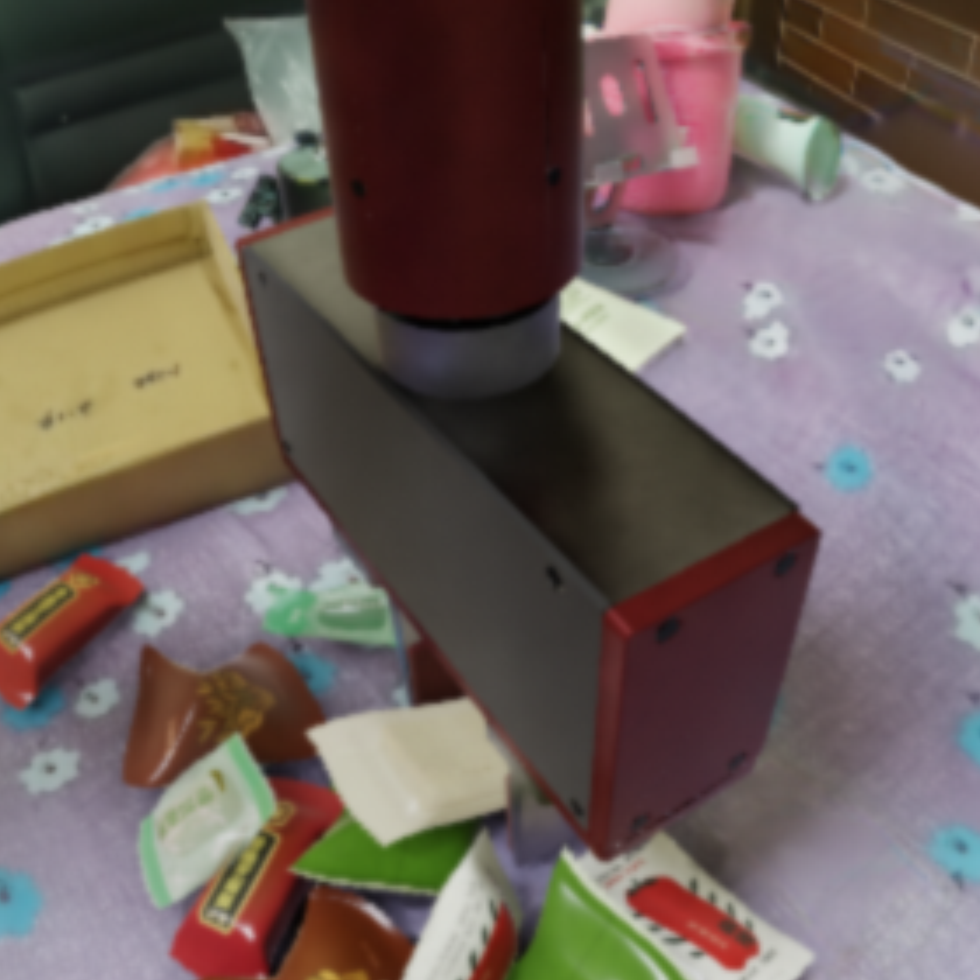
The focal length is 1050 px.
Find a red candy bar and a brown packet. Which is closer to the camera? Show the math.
Red candy bar: at (22, 670), depth ≈ 35.5 cm
Brown packet: at (218, 701), depth ≈ 32.3 cm
Comparison: 32.3 < 35.5
Answer: brown packet
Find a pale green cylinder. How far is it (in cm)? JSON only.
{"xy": [782, 141], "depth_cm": 56.6}
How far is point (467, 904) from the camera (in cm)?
26.2
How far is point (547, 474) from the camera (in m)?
0.180
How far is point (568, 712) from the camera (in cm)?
18.9
